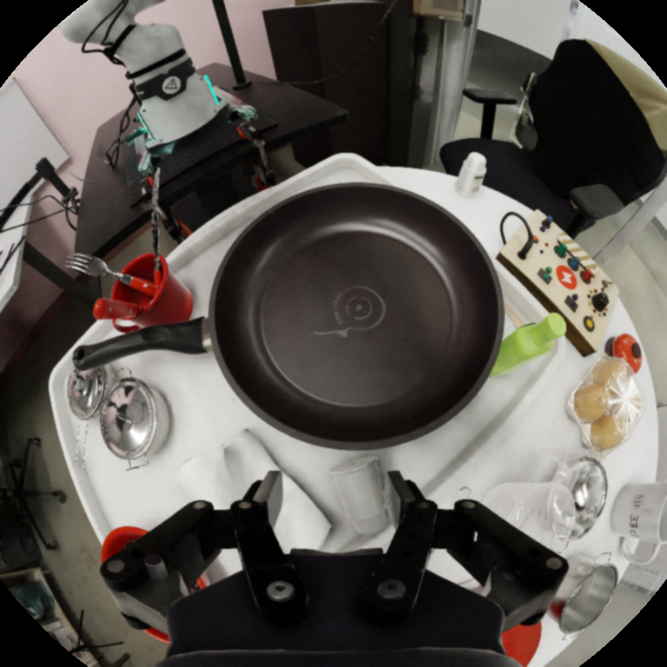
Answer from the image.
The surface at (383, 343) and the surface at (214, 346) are 7.0 inches apart.
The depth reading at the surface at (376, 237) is 14.3 inches.
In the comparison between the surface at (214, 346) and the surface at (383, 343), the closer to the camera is the surface at (214, 346).
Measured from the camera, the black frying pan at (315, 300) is 13.1 inches away.
